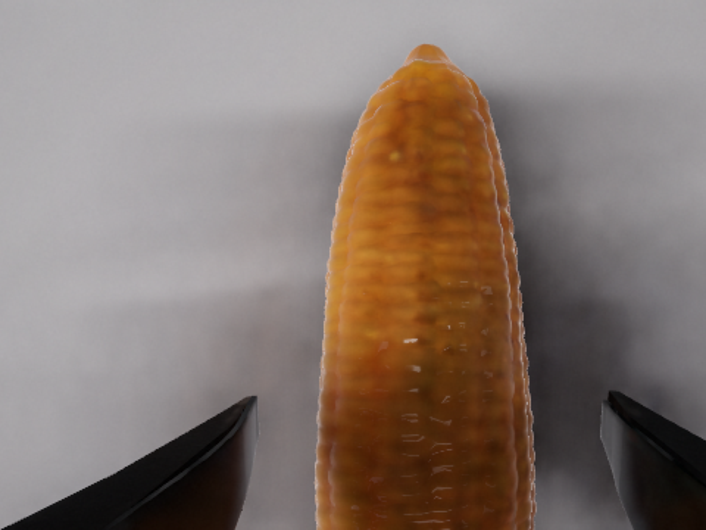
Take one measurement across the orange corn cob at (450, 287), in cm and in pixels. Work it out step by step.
Actual size ~ 4.2 cm
Opposite edges: (326, 287), (518, 287)
Size in the image = 518 - 326 = 192 px
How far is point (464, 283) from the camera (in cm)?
12.0
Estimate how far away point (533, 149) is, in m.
0.167
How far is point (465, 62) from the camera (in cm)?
16.9
